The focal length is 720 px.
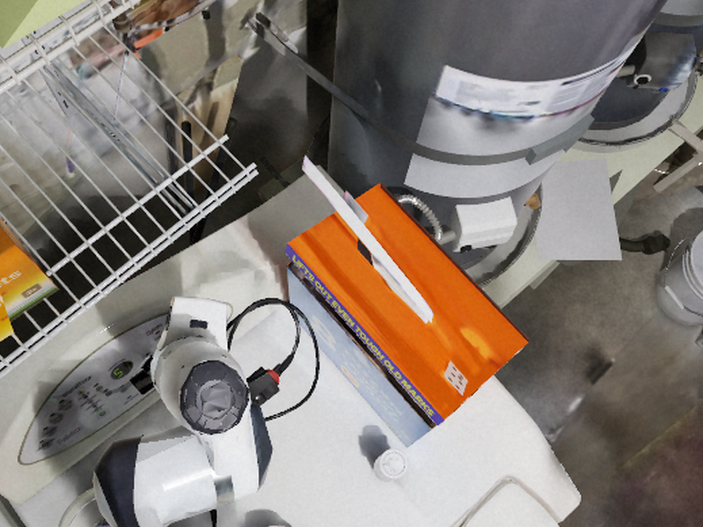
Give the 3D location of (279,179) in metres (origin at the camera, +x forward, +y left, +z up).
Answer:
(1.565, 0.155, 0.182)

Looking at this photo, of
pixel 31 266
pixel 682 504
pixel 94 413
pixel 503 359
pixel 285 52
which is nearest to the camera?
pixel 31 266

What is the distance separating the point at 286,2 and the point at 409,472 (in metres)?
0.85

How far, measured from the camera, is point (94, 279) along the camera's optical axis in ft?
5.10

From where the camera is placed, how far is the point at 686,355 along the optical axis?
215.8 cm

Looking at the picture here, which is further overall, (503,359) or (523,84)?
(523,84)

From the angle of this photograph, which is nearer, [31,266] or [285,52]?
[31,266]

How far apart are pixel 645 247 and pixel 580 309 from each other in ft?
0.93

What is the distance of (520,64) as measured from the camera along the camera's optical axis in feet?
3.06

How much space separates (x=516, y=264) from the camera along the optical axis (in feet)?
5.81

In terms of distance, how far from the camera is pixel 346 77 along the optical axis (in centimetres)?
121.6

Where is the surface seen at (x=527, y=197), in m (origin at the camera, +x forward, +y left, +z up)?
(1.447, -0.356, 0.134)

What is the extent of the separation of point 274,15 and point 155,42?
11.02 inches

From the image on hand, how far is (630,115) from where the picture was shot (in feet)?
6.03

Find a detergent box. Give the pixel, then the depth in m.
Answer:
(382, 335), 0.859 m

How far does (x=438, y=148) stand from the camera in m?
1.16

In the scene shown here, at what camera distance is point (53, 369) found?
96.8 cm

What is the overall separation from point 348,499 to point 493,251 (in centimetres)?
86.8
